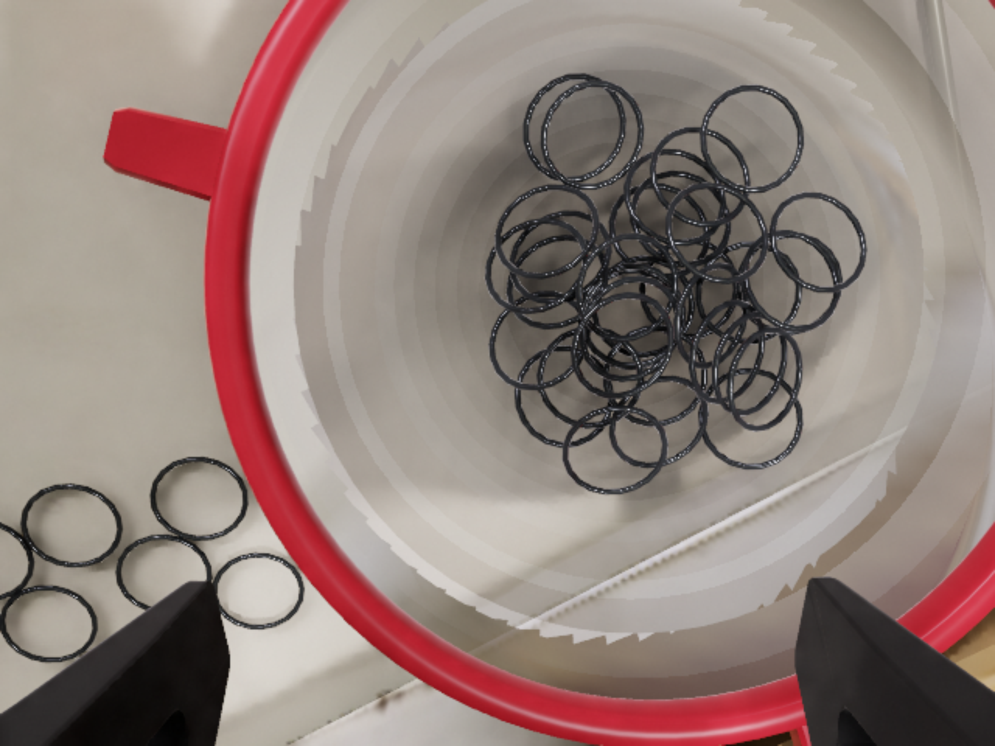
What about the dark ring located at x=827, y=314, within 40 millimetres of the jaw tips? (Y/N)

N

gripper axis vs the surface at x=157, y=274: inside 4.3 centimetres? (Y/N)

N

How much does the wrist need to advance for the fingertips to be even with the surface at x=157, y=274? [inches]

about 2.8 inches

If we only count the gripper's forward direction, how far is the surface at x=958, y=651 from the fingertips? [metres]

about 0.026 metres

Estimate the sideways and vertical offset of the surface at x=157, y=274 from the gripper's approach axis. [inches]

left 2.6 inches, up 0.5 inches

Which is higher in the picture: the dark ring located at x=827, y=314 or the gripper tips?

the dark ring located at x=827, y=314

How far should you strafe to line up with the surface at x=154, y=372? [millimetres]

left 68 millimetres

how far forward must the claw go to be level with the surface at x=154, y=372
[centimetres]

about 6.9 centimetres

